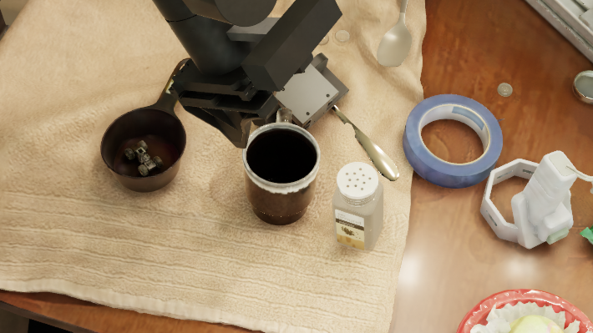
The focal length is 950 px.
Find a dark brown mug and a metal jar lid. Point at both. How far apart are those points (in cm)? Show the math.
Dark brown mug: pixel (288, 169), depth ~ 98.1 cm
Metal jar lid: pixel (584, 84), depth ~ 112.4 cm
Offset across the image ~ 34.8 cm
Depth offset = 112.4 - 98.1 = 14.3 cm
Distance = sqrt(offset across the image**2 + depth offset**2) = sqrt(34.8**2 + 14.3**2) = 37.6 cm
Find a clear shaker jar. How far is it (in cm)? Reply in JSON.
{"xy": [353, 231], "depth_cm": 93.2}
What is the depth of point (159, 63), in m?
1.05
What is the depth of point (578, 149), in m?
1.07
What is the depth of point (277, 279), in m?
0.94
